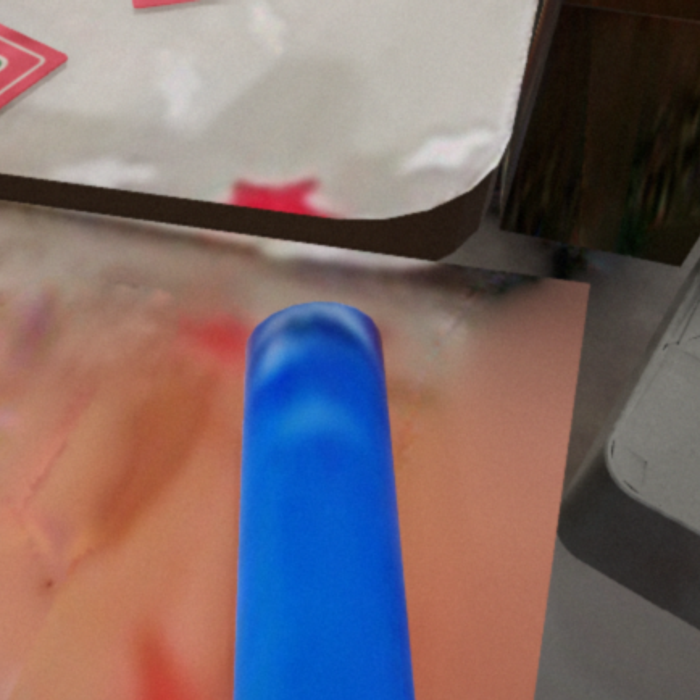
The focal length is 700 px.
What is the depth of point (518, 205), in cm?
112.2
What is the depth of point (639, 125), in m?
0.943
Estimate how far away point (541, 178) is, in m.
1.065
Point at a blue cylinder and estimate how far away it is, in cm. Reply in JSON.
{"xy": [307, 449], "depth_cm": 11.6}
